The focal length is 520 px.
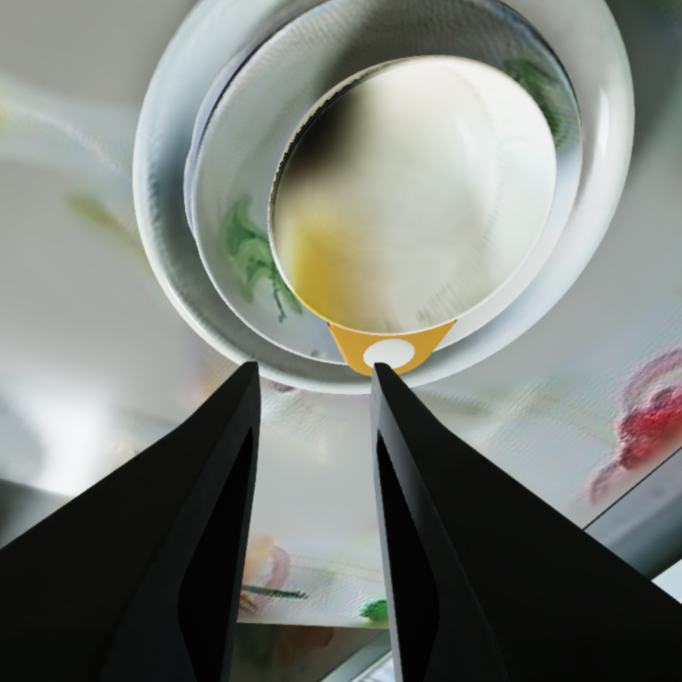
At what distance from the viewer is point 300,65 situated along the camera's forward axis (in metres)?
0.18

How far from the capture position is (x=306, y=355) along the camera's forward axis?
250 millimetres

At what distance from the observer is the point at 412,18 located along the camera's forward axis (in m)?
0.18

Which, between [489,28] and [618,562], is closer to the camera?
[618,562]

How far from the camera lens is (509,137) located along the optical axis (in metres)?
0.20

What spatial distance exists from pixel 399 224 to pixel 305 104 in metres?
0.07

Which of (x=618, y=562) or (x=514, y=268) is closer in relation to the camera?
(x=618, y=562)

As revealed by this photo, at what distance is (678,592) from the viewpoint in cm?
55.1

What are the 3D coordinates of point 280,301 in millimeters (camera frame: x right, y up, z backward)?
(-29, 19, -240)

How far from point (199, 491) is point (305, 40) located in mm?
160

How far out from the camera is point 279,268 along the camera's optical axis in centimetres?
19.0

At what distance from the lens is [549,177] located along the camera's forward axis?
0.623ft

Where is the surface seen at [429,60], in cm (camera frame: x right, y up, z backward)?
(2.7, 8.6, -15.5)

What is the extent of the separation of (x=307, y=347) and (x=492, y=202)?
107 millimetres

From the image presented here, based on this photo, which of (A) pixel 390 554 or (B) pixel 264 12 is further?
(B) pixel 264 12

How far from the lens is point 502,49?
0.615ft

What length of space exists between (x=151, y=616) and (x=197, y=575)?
1.76 inches
